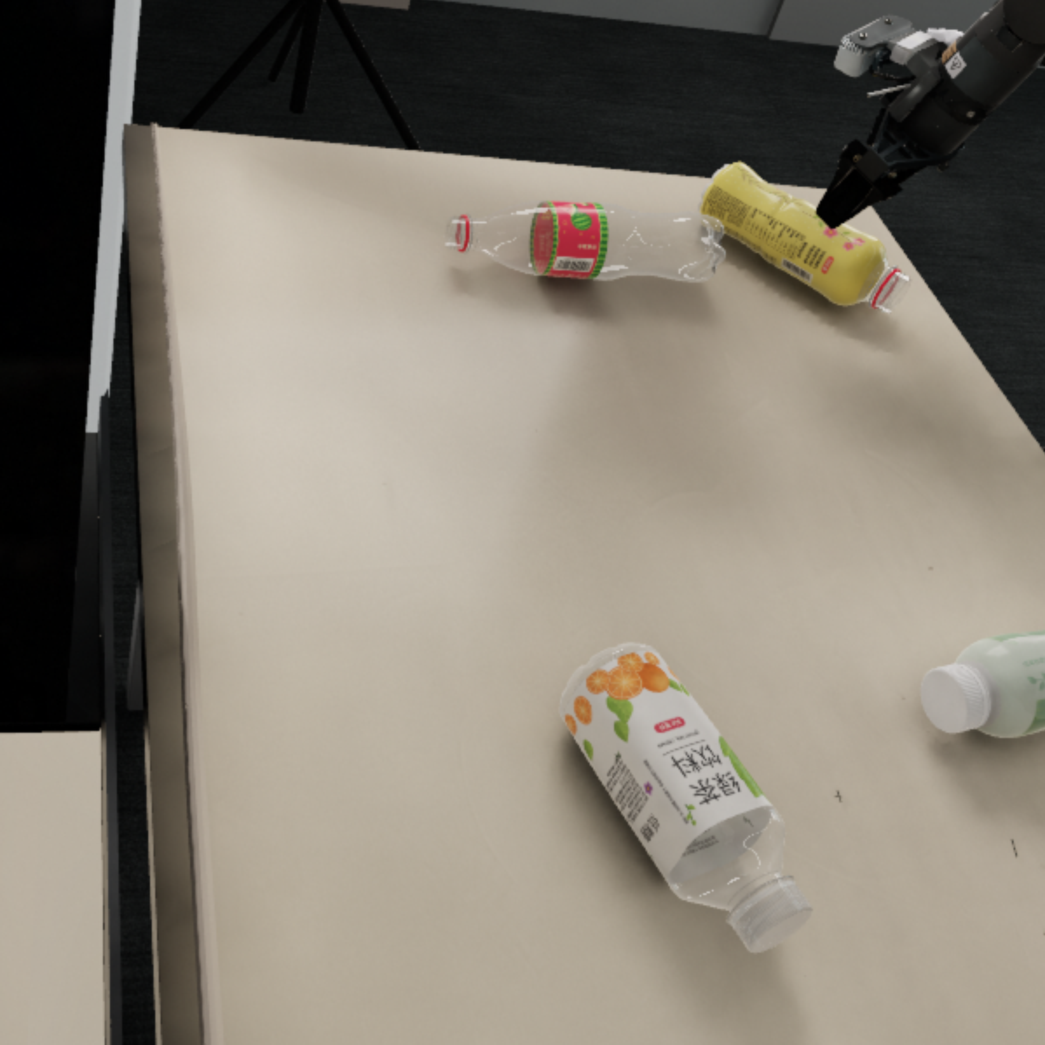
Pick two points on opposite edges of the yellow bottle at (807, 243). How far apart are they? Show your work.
Real size ≈ 19.3 cm
Edge pixels: (706, 186), (903, 297)
Apparent size = √((903 - 706)² + (297 - 186)²) = 226 px
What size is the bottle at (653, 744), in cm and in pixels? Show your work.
Real size ≈ 15.5 cm
Edge pixels: (594, 656), (758, 901)
Apparent size = √((758 - 594)² + (901 - 656)²) = 295 px
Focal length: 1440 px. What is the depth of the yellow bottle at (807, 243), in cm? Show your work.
Distance = focal length · real size / apparent size = 1440 · 19.3 / 226 = 123.0 cm
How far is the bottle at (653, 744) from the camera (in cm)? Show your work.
Distance = focal length · real size / apparent size = 1440 · 15.5 / 295 = 75.7 cm
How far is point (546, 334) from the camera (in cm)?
114.5
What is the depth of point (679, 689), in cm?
81.2
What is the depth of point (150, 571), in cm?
88.4
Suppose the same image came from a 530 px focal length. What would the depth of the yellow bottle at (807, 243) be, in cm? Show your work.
Distance = focal length · real size / apparent size = 530 · 19.3 / 226 = 45.3 cm
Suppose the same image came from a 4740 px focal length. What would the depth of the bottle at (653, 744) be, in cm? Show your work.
Distance = focal length · real size / apparent size = 4740 · 15.5 / 295 = 249.1 cm
